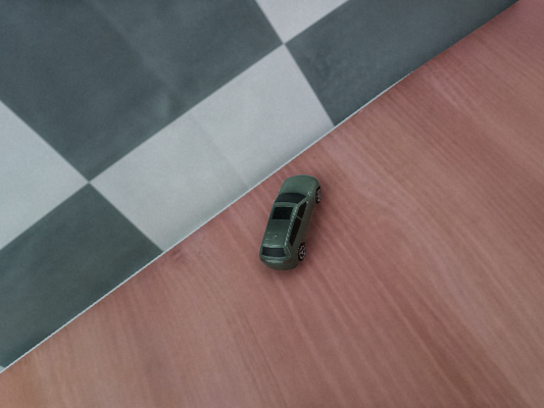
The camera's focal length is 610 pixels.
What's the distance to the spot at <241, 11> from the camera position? around 0.371m
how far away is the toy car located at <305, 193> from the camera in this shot around 0.394m
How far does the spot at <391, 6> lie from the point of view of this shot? around 0.393m
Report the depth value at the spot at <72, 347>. around 0.439m
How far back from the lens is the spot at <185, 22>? around 0.365m
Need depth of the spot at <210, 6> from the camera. around 0.364m
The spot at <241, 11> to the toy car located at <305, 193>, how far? around 0.119m
